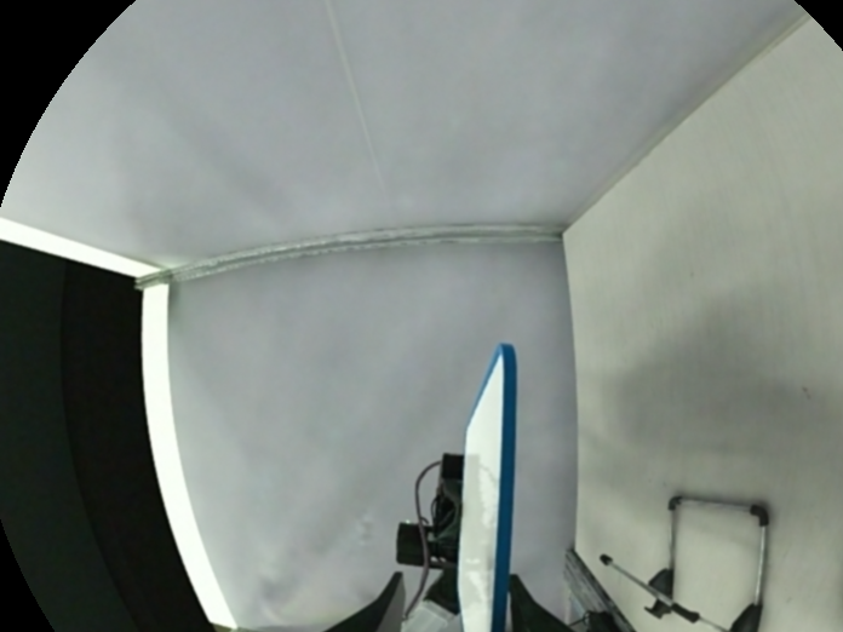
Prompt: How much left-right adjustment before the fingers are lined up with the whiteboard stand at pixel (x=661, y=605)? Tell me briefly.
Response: From here, 257 mm to the right.

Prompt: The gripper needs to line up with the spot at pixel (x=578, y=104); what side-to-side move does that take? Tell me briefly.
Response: Looks like 130 mm to the right.

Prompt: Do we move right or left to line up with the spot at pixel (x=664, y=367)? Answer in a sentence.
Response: It's right for the spot at pixel (x=664, y=367).

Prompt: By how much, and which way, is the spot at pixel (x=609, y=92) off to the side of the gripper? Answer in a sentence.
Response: I'd say 158 mm to the right.

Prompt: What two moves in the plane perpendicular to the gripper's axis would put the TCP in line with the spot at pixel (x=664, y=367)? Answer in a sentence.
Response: Shift 250 mm to the right and 138 mm up.

